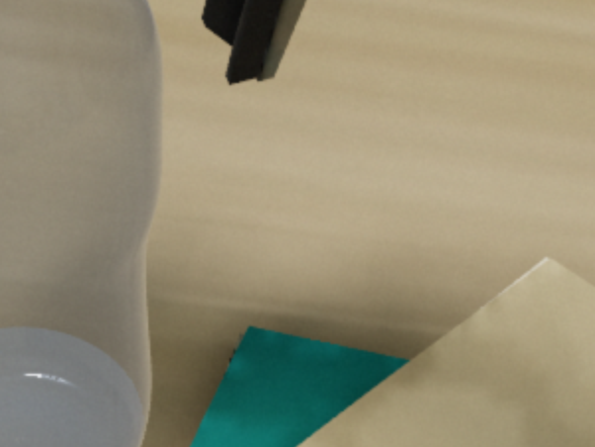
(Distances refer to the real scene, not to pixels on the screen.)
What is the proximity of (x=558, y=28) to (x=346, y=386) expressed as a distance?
0.177m

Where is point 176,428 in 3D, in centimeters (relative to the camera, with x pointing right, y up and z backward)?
(-3.3, -5.7, -97.2)

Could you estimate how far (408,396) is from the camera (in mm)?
940

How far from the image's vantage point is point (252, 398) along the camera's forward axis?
959 mm

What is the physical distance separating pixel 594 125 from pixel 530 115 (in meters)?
0.019

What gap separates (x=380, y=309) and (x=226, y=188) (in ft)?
0.209

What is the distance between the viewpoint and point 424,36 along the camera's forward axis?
1084mm

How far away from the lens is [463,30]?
42.79 inches

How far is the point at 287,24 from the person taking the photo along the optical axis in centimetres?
84.6

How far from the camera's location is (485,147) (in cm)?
105.3

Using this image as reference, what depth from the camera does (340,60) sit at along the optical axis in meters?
1.075

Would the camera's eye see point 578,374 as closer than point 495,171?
Yes

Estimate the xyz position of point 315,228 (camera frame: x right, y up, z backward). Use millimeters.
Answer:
(5, -1, -1026)

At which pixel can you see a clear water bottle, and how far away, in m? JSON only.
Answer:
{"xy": [8, 362], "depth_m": 0.884}

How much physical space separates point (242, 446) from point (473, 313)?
0.096 meters

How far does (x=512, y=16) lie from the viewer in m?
1.092
